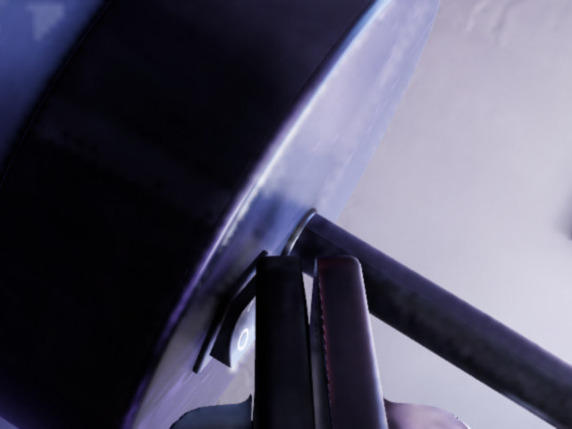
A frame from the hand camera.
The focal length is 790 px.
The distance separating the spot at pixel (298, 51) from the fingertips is 0.04 meters.
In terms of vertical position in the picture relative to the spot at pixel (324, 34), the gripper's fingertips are further down.
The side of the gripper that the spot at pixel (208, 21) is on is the left.
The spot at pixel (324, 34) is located 0.04 meters from the end effector's fingertips.
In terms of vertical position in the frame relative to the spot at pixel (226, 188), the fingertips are further down.
